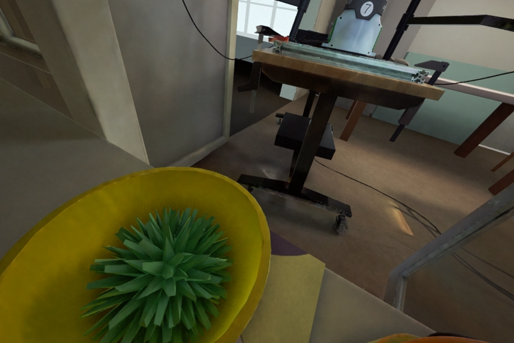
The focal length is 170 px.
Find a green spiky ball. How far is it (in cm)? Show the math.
Position in the image: (146, 275)
Opposite edges: (95, 259), (219, 314)
Size in pixels = sqrt((219 - 95)**2 + (314 - 259)**2) = 136 px
Physical size ~ 3.5 cm
Depth = focal length * physical size / size in pixels = 170 * 3.5 / 136 = 4.4 cm
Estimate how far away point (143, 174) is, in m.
0.06
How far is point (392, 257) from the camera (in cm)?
85.0
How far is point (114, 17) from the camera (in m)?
0.54
